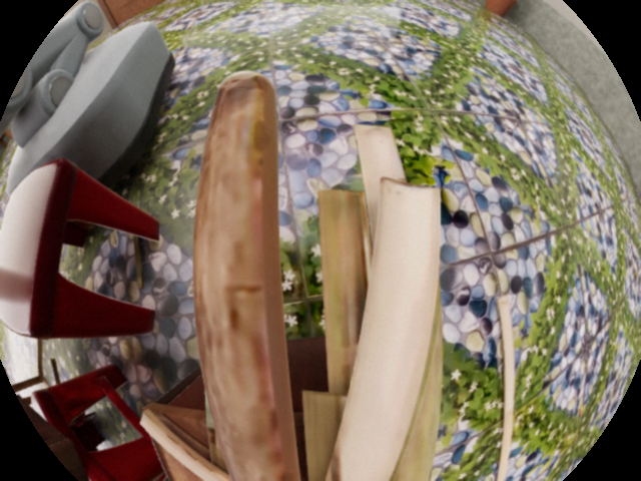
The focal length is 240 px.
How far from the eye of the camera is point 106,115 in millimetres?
284

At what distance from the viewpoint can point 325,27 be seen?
0.665 meters

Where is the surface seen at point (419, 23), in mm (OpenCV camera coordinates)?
(482, -1060, 728)

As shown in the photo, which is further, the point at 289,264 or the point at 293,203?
the point at 293,203

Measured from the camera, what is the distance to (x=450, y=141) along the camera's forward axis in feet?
1.637

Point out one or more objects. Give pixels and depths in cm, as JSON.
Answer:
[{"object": "loose light wooden strip", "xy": [506, 337], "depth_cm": 36.1}, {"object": "machete", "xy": [253, 326], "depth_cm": 7.7}, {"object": "long pale wooden strip", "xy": [365, 412], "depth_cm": 10.5}, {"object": "red stool", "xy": [75, 205], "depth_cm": 19.8}]

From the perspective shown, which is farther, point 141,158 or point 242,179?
point 141,158

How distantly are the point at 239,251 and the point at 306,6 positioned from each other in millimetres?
1342

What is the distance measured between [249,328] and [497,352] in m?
0.534

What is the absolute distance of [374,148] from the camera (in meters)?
0.171

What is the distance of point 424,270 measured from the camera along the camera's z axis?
0.408 feet

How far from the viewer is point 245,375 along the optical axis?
71 mm

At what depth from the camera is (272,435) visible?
6.8cm

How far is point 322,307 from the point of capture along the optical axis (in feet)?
1.293

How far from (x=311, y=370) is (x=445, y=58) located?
105.5 cm

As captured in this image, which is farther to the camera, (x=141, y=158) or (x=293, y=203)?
(x=141, y=158)

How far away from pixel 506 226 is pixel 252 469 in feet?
2.019

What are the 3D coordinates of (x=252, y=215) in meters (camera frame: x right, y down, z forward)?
(-0.026, -0.009, 0.088)
